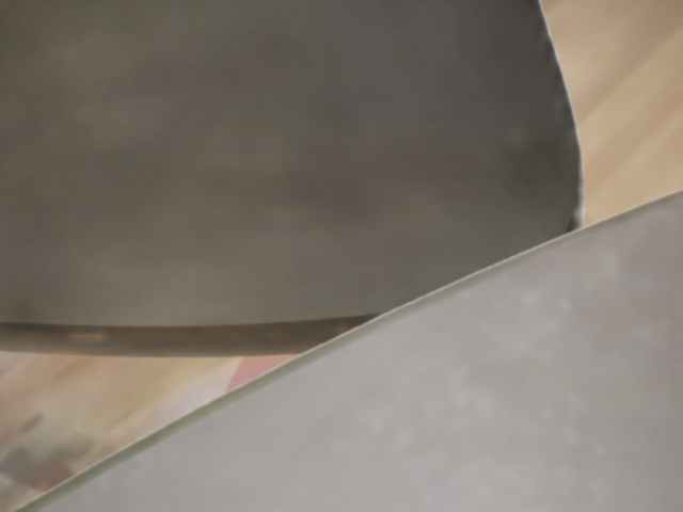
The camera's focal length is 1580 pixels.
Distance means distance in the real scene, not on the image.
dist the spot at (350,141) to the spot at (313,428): 350 millimetres.
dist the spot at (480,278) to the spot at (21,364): 868 millimetres.
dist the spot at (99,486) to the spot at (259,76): 375 millimetres.
